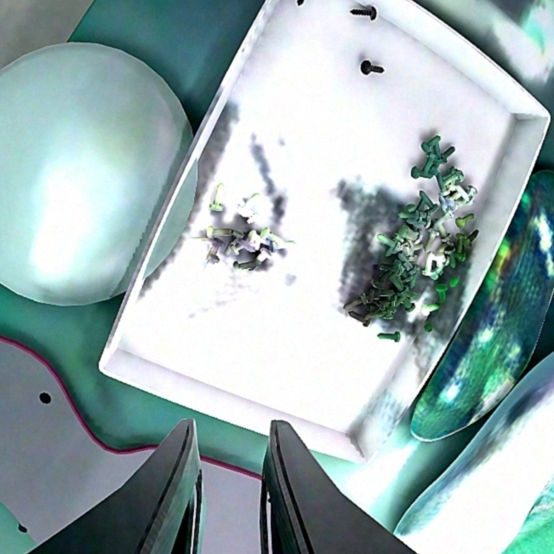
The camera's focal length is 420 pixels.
foreground pick, the screws at (373, 310) vs the pale rounded disc at (58, 189) = the pale rounded disc
measured depth of the surface at (218, 265) = 0.147m
measured depth of the surface at (19, 136) = 0.110m
sensor-to-surface at (231, 467) distance = 0.167m
the surface at (99, 419) distance from viewpoint = 0.157m
